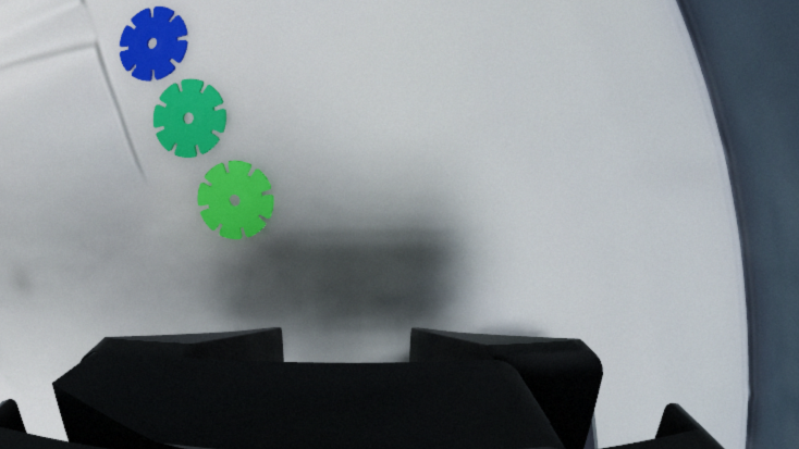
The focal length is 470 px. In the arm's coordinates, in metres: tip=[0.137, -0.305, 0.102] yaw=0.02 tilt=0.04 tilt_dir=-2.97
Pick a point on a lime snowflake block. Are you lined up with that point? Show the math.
Lime snowflake block: pixel (253, 198)
Going straight down, the gripper lands at: (353, 291)
Offset right in the picture ≈ -0.040 m
Offset up in the picture ≈ 0.040 m
Picture right, in the arm's axes = (cos(yaw), sin(yaw)) = (cos(0.02), sin(0.02)) = (1.000, 0.020)
Picture up, in the arm's axes = (-sin(yaw), cos(yaw)) = (-0.020, 1.000)
Move = offset right × picture right + offset up × picture up = -0.040 × (1.000, 0.020) + 0.040 × (-0.020, 1.000) = (-0.041, 0.039) m
Goal = tip + move = (0.137, -0.305) + (-0.041, 0.039) = (0.096, -0.266) m
Distance to move = √((-0.041)² + 0.039²) = 0.057 m
Lined up (within 0.02 m)? 0.057 ≥ 0.02, so no
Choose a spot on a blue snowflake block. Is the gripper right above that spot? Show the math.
Blue snowflake block: pixel (135, 49)
Going straight down, the gripper lands at: (353, 291)
Offset right in the picture ≈ -0.092 m
Offset up in the picture ≈ 0.105 m
Picture right, in the arm's axes = (cos(yaw), sin(yaw)) = (cos(0.02), sin(0.02)) = (1.000, 0.020)
Picture up, in the arm's axes = (-sin(yaw), cos(yaw)) = (-0.020, 1.000)
Move = offset right × picture right + offset up × picture up = -0.092 × (1.000, 0.020) + 0.105 × (-0.020, 1.000) = (-0.094, 0.103) m
Goal = tip + move = (0.137, -0.305) + (-0.094, 0.103) = (0.043, -0.202) m
Distance to move = √((-0.094)² + 0.103²) = 0.139 m
Lined up (within 0.02 m)? 0.139 ≥ 0.02, so no
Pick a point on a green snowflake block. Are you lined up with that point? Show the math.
Green snowflake block: pixel (212, 117)
Going straight down, the gripper lands at: (353, 291)
Offset right in the picture ≈ -0.057 m
Offset up in the picture ≈ 0.073 m
Picture right, in the arm's axes = (cos(yaw), sin(yaw)) = (cos(0.02), sin(0.02)) = (1.000, 0.020)
Picture up, in the arm's axes = (-sin(yaw), cos(yaw)) = (-0.020, 1.000)
Move = offset right × picture right + offset up × picture up = -0.057 × (1.000, 0.020) + 0.073 × (-0.020, 1.000) = (-0.058, 0.072) m
Goal = tip + move = (0.137, -0.305) + (-0.058, 0.072) = (0.079, -0.233) m
Distance to move = √((-0.058)² + 0.072²) = 0.092 m
Lined up (within 0.02 m)? 0.092 ≥ 0.02, so no
